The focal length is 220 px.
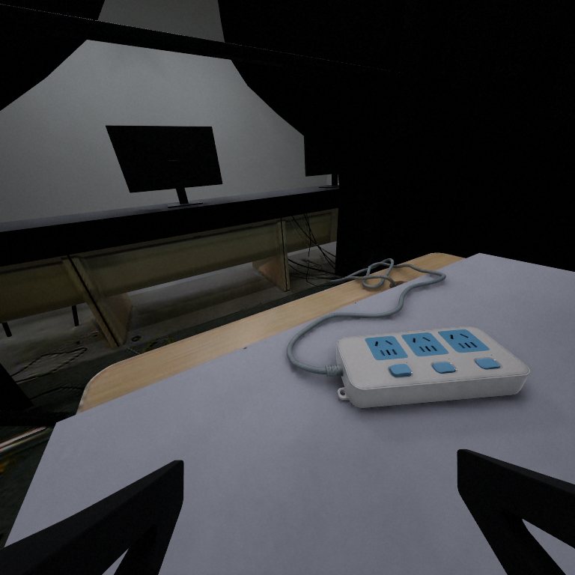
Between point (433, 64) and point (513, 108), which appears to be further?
point (433, 64)

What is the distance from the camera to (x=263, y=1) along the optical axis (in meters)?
0.946

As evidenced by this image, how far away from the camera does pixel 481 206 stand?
1.128 meters

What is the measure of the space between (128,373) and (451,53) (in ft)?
5.647

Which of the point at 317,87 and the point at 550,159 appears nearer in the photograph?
the point at 550,159

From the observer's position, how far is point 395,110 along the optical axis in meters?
1.140

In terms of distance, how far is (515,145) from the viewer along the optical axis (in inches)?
37.41

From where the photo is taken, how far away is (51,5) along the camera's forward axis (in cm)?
59.7

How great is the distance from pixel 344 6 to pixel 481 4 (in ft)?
1.859

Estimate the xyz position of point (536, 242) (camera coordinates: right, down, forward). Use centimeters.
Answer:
(108.4, -19.7, 96.7)

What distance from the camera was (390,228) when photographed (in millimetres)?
1367

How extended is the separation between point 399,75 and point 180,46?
96.6 centimetres

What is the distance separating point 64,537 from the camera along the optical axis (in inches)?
1.44

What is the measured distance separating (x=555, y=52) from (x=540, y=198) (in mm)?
491

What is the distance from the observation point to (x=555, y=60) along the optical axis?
0.794 meters

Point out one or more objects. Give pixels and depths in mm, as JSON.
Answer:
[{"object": "white power strip", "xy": [457, 352], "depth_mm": 226}]

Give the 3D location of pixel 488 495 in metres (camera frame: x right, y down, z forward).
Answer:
(0.055, 0.057, 0.061)
